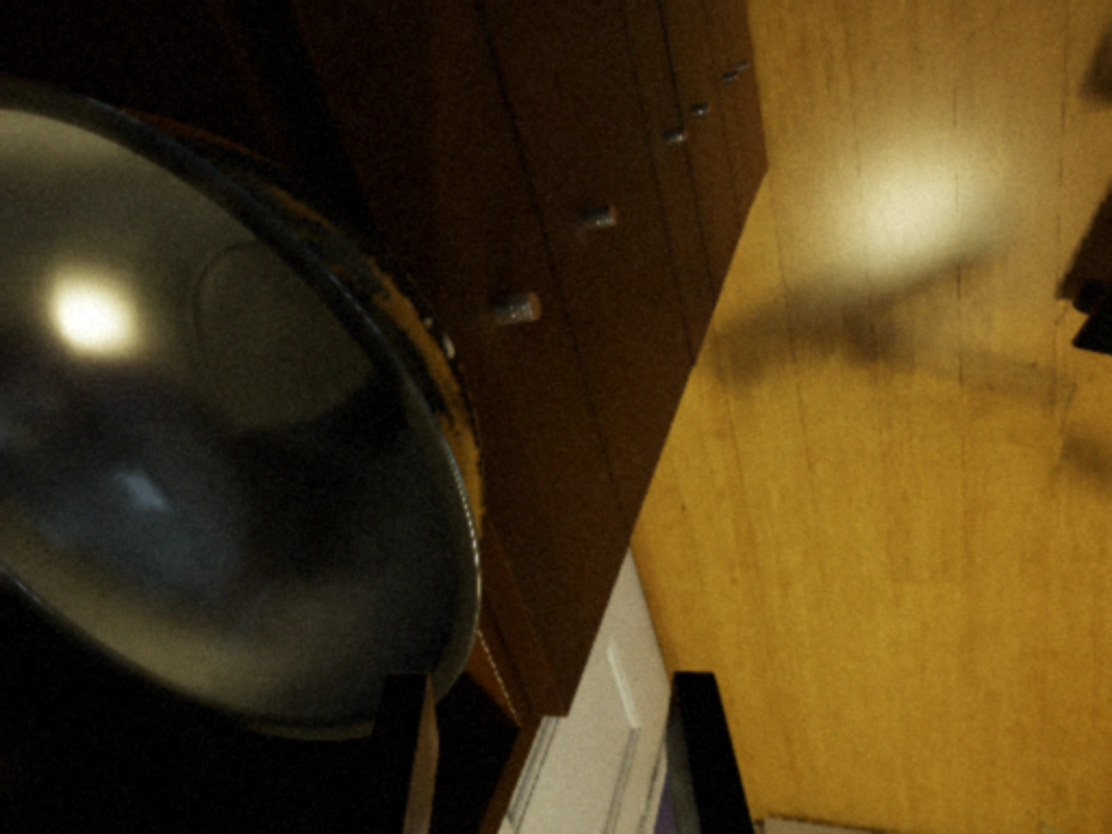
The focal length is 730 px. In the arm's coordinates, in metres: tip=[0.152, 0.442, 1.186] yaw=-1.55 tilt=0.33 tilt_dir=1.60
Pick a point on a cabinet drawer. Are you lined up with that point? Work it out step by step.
Cabinet drawer: pixel (567, 168)
Where the gripper would land: (813, 41)
Gap right in the picture ≈ -0.092 m
Gap up in the picture ≈ 0.015 m (as if seen from straight overhead; perspective puts the point's pixel below the landing spot)
Picture right, in the arm's axes = (cos(yaw), sin(yaw)) = (cos(-1.55), sin(-1.55)) = (0.021, -1.000)
Picture up, in the arm's axes = (-sin(yaw), cos(yaw)) = (1.000, 0.021)
Move = gap right × picture right + gap up × picture up = -0.092 × (0.021, -1.000) + 0.015 × (1.000, 0.021) = (0.013, 0.092) m
New position = tip + move = (0.152, 0.442) + (0.013, 0.092) = (0.165, 0.534) m
Distance to move = √(0.013² + 0.092²) = 0.093 m
Lined up (within 0.02 m)? 0.093 ≥ 0.02, so no
